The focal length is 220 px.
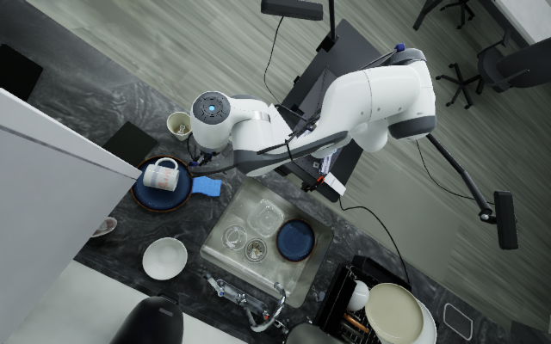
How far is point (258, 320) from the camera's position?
0.91m

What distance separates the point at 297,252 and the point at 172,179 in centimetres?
71.5

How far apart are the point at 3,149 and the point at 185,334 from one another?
691 mm

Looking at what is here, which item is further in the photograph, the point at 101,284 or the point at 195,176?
the point at 101,284

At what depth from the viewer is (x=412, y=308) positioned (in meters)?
0.87

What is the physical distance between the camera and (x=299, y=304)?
1002 mm

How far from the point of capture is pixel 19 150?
0.525ft

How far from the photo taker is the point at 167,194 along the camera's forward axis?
861mm

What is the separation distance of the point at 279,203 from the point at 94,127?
0.83 meters

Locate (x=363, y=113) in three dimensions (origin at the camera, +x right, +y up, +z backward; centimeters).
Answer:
(18.1, 11.9, -45.0)

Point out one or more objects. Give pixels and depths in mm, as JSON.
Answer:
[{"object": "large cream plate", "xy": [400, 324], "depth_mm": 865}, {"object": "clear round container", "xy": [232, 236], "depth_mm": 1059}, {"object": "white bowl", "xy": [157, 255], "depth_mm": 820}, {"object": "white cup", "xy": [157, 175], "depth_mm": 784}, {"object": "dark blue plate", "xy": [294, 246], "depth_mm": 1144}, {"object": "blue sponge", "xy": [213, 190], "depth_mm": 899}]

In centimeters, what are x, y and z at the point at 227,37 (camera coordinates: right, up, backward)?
(-43.0, 121.2, -197.6)

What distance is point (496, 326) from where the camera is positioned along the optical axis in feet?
4.46

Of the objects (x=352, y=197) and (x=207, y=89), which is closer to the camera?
(x=207, y=89)

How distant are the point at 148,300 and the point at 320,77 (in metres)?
1.31

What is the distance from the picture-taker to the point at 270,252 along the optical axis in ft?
3.68

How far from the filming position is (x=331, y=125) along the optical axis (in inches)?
17.73
